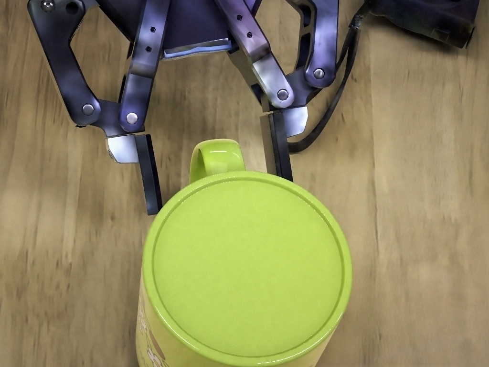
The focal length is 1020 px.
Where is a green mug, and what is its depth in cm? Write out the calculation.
Location: (224, 273)
Edges: (142, 252), (350, 252)
Span in the image = 350 - 142 = 208 px
Real span ≈ 8.3 cm
Depth = focal length * real span / span in the image = 1020 * 8.3 / 208 = 40.7 cm
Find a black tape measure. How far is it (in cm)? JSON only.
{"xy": [429, 15], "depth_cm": 55.6}
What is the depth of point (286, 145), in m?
0.461
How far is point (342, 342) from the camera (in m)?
0.494
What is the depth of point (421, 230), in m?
0.526
